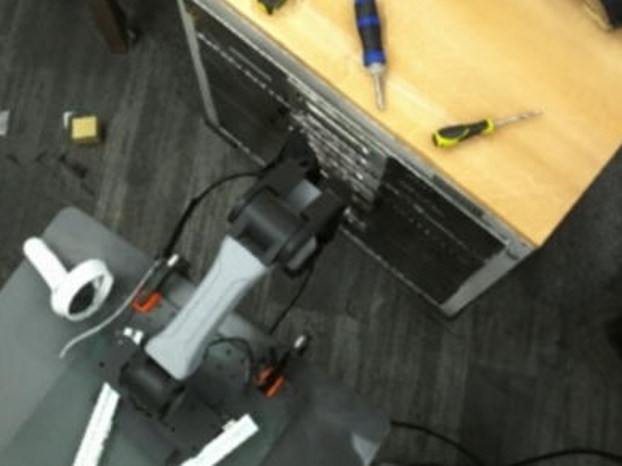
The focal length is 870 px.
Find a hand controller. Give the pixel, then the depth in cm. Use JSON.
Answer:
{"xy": [72, 293], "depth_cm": 122.4}

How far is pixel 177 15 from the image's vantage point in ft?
7.414

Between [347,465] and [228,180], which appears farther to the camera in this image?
[228,180]

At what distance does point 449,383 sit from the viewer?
2051 mm

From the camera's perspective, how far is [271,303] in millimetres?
2086

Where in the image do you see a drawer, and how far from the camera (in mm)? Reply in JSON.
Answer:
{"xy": [284, 76], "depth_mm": 1359}

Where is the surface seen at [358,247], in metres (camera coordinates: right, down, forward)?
(0.115, 0.035, 2.124)

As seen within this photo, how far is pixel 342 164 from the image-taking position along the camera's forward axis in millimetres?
1530

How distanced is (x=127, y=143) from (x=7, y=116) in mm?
313

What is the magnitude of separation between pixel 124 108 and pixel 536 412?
49.25 inches

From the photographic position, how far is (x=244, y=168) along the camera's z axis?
2.165 meters

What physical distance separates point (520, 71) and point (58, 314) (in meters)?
0.781

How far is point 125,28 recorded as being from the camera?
218.9 centimetres

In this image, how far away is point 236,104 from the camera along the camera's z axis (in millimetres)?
1720

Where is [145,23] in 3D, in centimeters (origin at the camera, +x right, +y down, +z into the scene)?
(-43.1, -54.5, 225.3)

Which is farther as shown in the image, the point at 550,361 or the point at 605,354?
the point at 550,361

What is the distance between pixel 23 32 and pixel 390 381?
1286 millimetres

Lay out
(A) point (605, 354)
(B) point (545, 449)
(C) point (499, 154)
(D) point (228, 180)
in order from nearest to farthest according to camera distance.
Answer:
(C) point (499, 154) < (A) point (605, 354) < (B) point (545, 449) < (D) point (228, 180)

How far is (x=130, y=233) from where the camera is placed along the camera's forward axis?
2.120 metres
